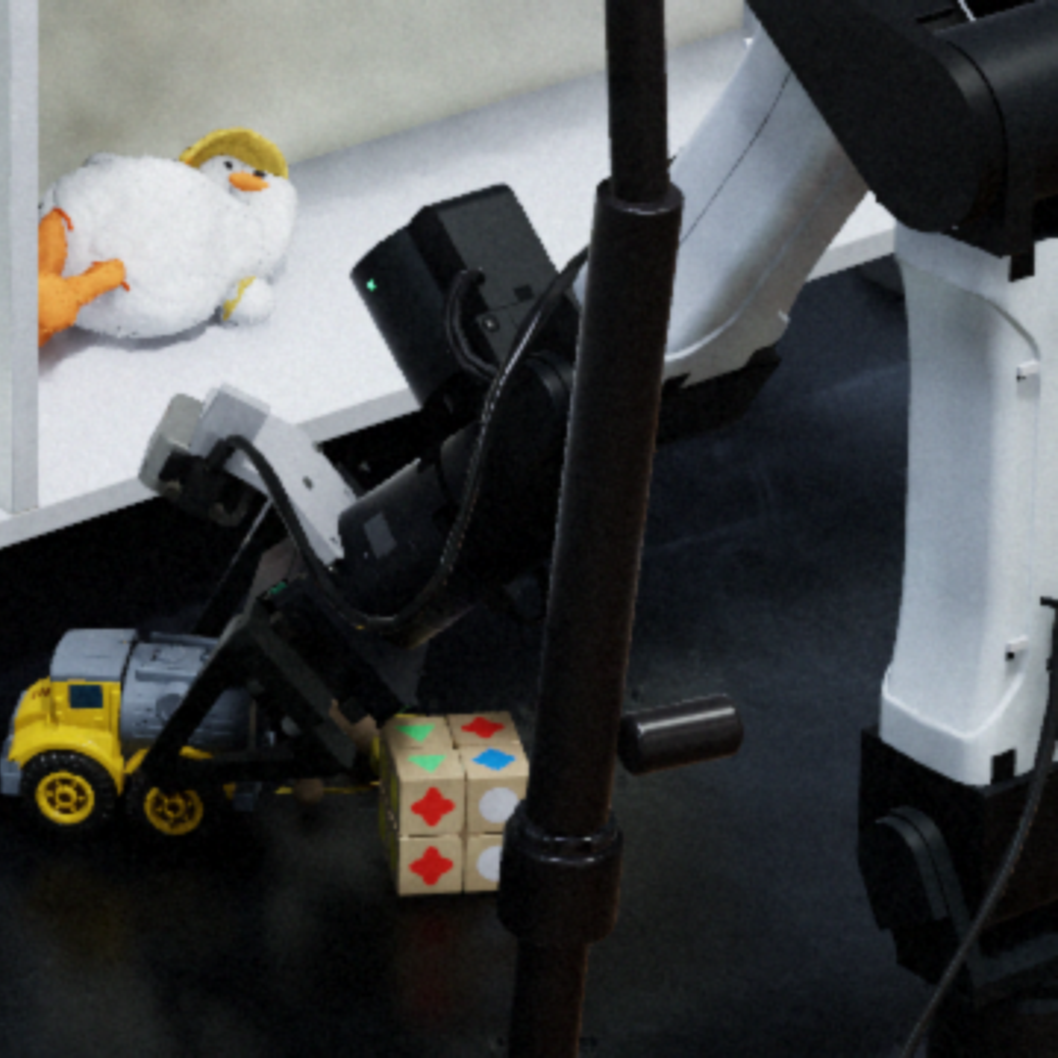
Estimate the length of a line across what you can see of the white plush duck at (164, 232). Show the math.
Real span ≈ 6.9 cm
Opposite edges: (156, 159), (175, 331)
Span in the image = √((175 − 156)² + (331 − 159)²) = 173 px
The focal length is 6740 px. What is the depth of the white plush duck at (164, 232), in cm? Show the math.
Distance from the camera = focal length × real span ÷ span in the image = 6740 × 6.9 ÷ 173 = 268.8 cm
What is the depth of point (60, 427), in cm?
264.5
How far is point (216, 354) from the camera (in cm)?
270.7
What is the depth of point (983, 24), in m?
2.173
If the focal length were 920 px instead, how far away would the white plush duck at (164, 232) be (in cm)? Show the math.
Distance from the camera = focal length × real span ÷ span in the image = 920 × 6.9 ÷ 173 = 36.7 cm
